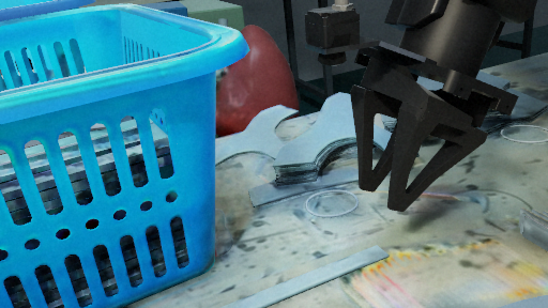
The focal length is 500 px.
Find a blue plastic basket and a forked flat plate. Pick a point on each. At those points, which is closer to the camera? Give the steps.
Blue plastic basket: pixel (33, 108), depth ≈ 24.6 cm
Forked flat plate: pixel (258, 138), depth ≈ 62.2 cm
Compare the depths: 24.6 < 62.2
Closer: blue plastic basket
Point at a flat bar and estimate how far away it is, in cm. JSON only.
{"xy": [368, 256], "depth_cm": 38.3}
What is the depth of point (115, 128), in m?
0.29
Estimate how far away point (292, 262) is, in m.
0.39
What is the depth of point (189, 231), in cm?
35.7
